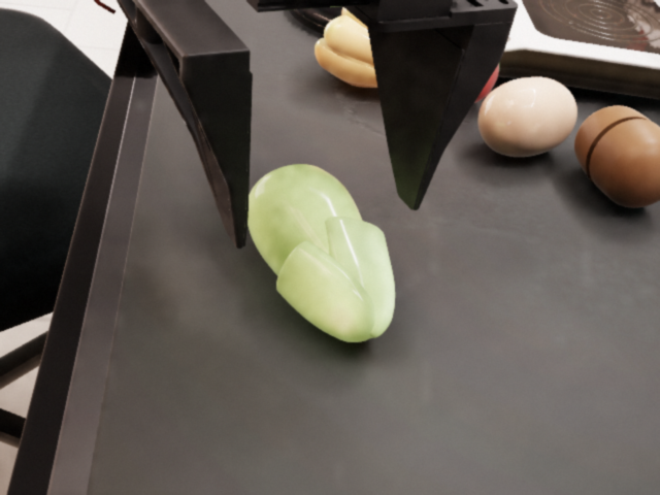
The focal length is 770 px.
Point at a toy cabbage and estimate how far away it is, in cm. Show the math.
Pixel: (286, 215)
Edge pixels: (278, 292), (363, 220)
Size in pixels = √((363 − 278)² + (292 − 220)²) = 111 px
Physical size ≈ 4.4 cm
Depth = focal length × physical size ÷ size in pixels = 770 × 4.4 ÷ 111 = 30.5 cm
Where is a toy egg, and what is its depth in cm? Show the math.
Pixel: (539, 119)
Edge pixels: (478, 117), (577, 117)
Size in pixels = 577 − 478 = 99 px
Physical size ≈ 5.5 cm
Depth = focal length × physical size ÷ size in pixels = 770 × 5.5 ÷ 99 = 42.8 cm
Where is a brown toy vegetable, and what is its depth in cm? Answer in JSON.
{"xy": [587, 138], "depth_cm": 40.6}
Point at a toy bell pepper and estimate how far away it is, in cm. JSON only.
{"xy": [351, 75], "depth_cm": 45.0}
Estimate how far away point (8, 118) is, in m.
0.779
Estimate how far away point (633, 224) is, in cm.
40.1
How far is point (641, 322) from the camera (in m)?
0.341
